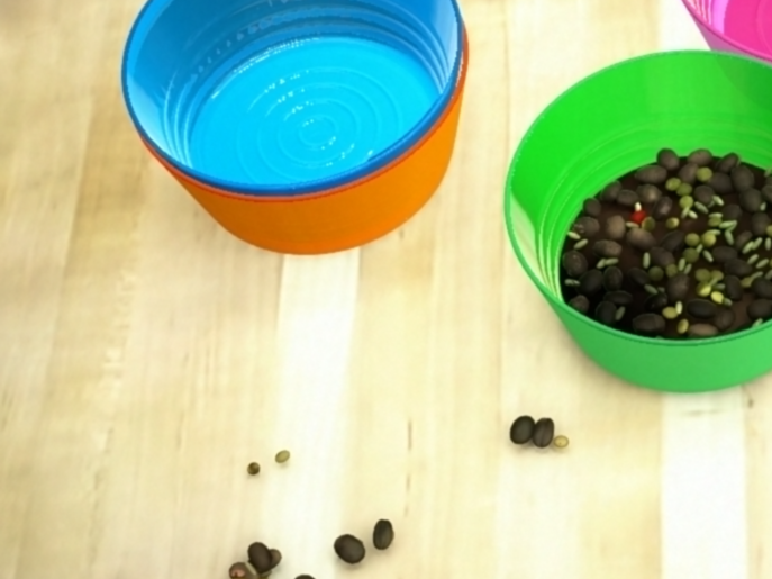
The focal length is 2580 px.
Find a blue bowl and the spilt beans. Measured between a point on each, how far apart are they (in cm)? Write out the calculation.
Blue bowl: pixel (298, 30), depth ≈ 94.6 cm
Spilt beans: pixel (546, 427), depth ≈ 84.7 cm
Difference in the image plane ≈ 16.4 cm
Depth difference = 94.6 - 84.7 = 9.9 cm
Straight-line distance = sqrt(difference in the image plane^2 + depth difference^2) = sqrt(16.4^2 + 9.9^2) = 19.2 cm
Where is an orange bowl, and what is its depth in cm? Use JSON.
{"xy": [332, 217], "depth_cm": 87.1}
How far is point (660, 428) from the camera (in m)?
0.847
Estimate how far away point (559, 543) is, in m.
0.825
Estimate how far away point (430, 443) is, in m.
0.853
